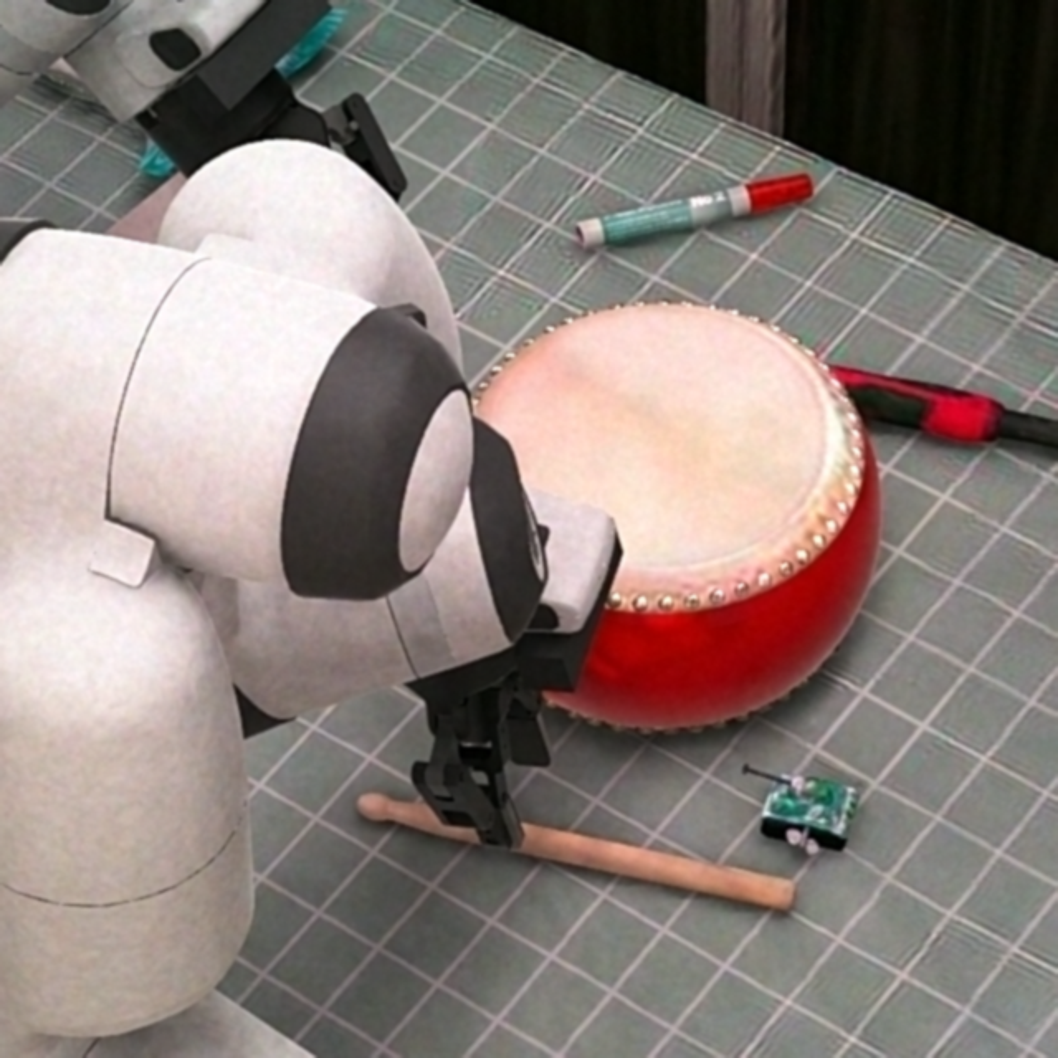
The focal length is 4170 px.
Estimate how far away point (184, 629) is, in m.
1.461
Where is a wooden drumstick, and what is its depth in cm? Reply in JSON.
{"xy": [748, 886], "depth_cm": 212.9}
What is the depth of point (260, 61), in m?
2.141
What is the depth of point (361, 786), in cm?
219.3
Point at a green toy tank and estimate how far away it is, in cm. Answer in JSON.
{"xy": [820, 815], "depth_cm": 214.7}
